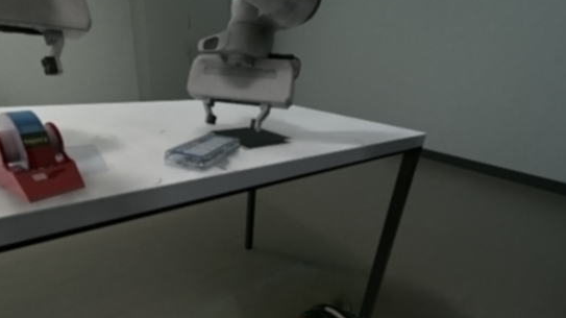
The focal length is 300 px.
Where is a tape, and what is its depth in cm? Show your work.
Position in the image: (37, 143)
Endpoints: (16, 111), (41, 199)
Apparent span = √((41 - 16)² + (199 - 111)²) = 91 px
True span ≈ 10.0 cm
Distance from the camera = focal length × true span / apparent span = 300 × 10.0 / 91 = 33.0 cm
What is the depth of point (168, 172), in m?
0.404
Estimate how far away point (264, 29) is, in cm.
50.2
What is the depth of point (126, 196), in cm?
34.3
